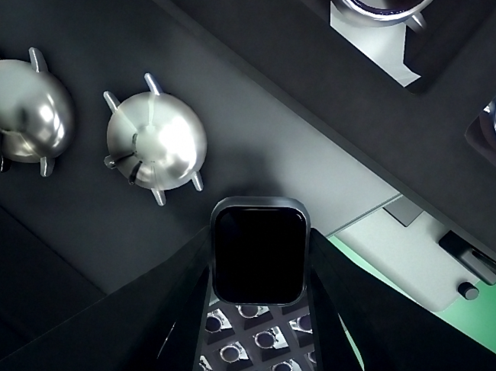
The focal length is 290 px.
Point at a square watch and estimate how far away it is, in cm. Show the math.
Location: (261, 269)
Edges: (211, 250), (308, 252)
Apparent span = √((308 − 211)² + (252 − 250)²) = 97 px
True span ≈ 3.6 cm
Depth = focal length × true span ÷ apparent span = 290 × 3.6 ÷ 97 = 10.8 cm
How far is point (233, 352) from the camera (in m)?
0.558
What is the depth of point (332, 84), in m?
0.082
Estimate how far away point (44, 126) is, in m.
0.115
